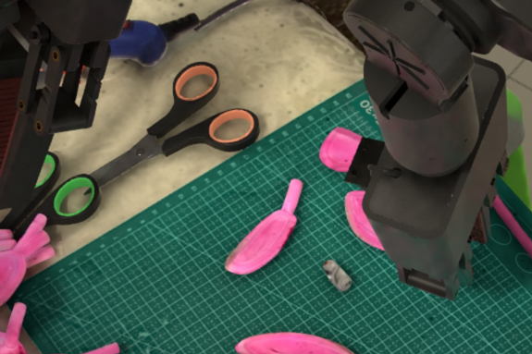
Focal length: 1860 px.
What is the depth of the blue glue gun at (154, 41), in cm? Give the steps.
Actual size ~ 2.7 cm
Opposite edges: (153, 23), (157, 62)
Apparent size = sqrt((157 - 153)**2 + (62 - 23)**2) = 39 px
Depth = focal length * actual size / apparent size = 1860 * 2.7 / 39 = 128.8 cm
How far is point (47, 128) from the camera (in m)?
1.028
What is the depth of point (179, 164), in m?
1.211
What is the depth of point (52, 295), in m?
1.161
